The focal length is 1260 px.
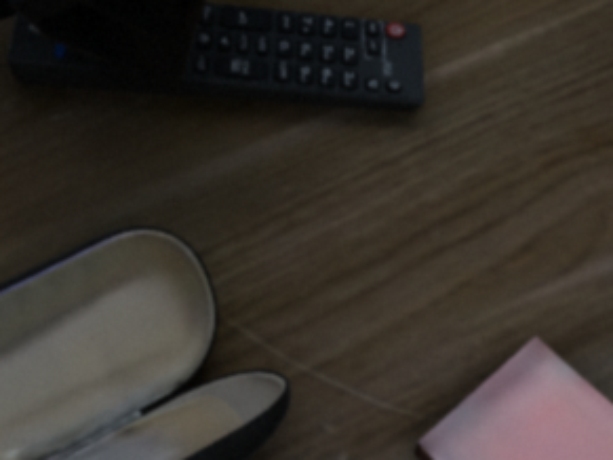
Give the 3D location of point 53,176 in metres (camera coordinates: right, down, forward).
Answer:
(-0.098, -0.021, 0.484)

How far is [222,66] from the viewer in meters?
0.496

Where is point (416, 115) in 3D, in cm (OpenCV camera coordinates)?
(4.4, -4.6, 51.4)

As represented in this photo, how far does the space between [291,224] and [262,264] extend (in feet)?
0.070

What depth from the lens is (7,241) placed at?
18.31 inches

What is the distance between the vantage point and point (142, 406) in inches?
16.77

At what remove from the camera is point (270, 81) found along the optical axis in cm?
49.7

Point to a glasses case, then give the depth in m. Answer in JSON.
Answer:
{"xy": [70, 315], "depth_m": 0.419}

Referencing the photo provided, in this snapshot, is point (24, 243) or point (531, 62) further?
point (531, 62)

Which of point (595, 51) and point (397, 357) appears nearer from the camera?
point (397, 357)

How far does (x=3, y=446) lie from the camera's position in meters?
0.413

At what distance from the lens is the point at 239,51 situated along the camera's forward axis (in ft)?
1.649

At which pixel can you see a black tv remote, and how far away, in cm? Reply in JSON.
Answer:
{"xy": [262, 72], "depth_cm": 49.6}

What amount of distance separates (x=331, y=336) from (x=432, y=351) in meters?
0.035

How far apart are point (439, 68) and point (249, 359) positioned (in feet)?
0.520

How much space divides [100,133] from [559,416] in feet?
0.663

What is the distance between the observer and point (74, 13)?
1.440 feet

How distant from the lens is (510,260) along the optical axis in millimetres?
478
